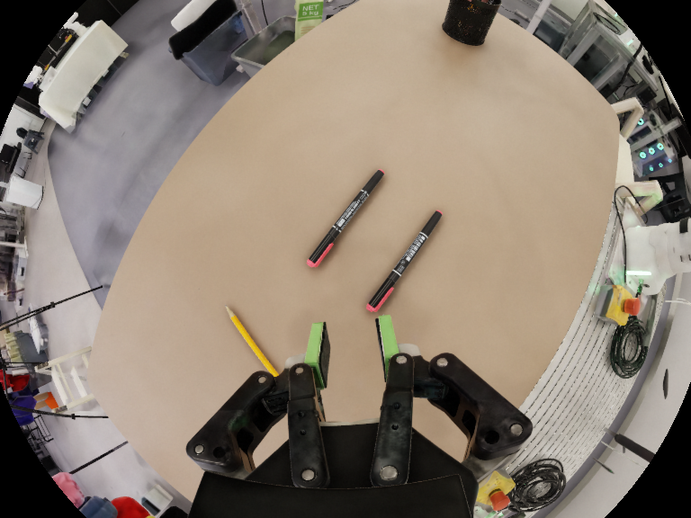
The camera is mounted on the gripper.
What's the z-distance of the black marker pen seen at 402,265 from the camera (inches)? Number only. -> 10.1
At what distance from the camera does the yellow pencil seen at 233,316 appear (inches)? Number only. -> 10.6
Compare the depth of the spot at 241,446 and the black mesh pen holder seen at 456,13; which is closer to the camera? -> spot at 241,446
